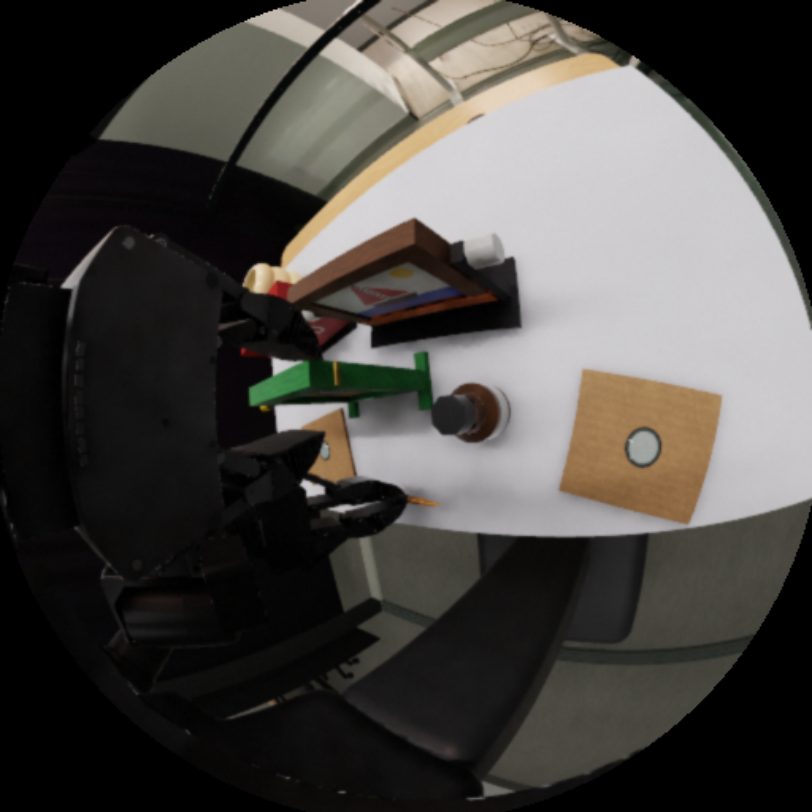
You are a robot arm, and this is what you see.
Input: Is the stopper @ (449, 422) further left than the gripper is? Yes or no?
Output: no
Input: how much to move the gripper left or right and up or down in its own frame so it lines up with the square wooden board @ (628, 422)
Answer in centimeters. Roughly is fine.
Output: right: 24 cm / down: 2 cm
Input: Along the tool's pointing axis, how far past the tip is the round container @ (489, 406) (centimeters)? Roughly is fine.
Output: 6 cm
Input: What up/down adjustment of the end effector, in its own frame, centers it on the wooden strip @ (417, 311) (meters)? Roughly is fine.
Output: up: 0.08 m
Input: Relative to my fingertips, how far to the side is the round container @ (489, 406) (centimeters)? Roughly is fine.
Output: right: 12 cm
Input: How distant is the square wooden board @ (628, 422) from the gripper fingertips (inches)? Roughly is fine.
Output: 9 in
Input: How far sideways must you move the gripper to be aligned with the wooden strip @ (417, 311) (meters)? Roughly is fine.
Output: right: 0.06 m
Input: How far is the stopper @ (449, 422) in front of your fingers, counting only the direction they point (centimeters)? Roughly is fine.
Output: 4 cm
